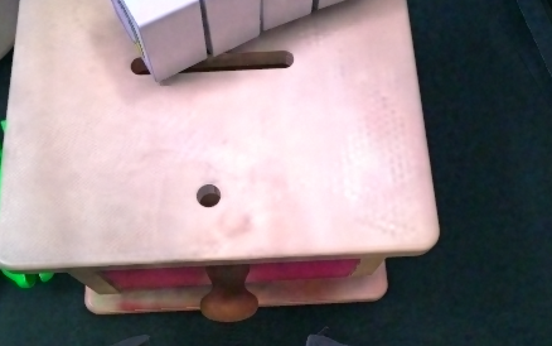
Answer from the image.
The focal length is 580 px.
> farther from camera: the point at column 245, row 35 or the point at column 456, row 1?
the point at column 456, row 1
> Give the depth of the point at column 212, row 115 relative to the camera.
about 209 millimetres
> How far back from the lens is the point at column 115, row 216?
about 194 millimetres
> The point at column 148, row 18 — depth?
about 180 millimetres
> Estimate how far from the lens the point at column 221, row 217 is.
about 195 millimetres
> please estimate depth for the point at column 236, row 37
about 212 millimetres
> Not the pixel distance, the real one: how far is the point at column 115, row 216 from the point at column 245, row 35?
about 80 millimetres
